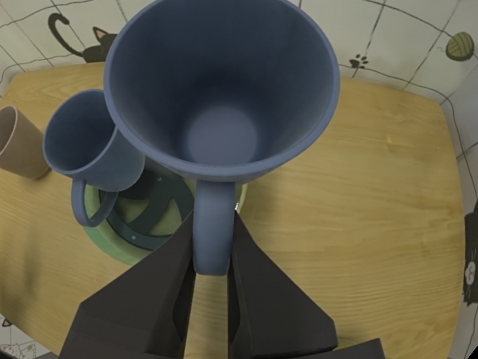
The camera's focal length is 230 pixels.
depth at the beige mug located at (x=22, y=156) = 23.6 cm.
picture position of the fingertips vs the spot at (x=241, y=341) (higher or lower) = Higher.
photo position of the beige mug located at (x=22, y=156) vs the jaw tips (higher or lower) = Higher.
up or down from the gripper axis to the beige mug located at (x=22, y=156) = Down.
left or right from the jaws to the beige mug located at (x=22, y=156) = Left.
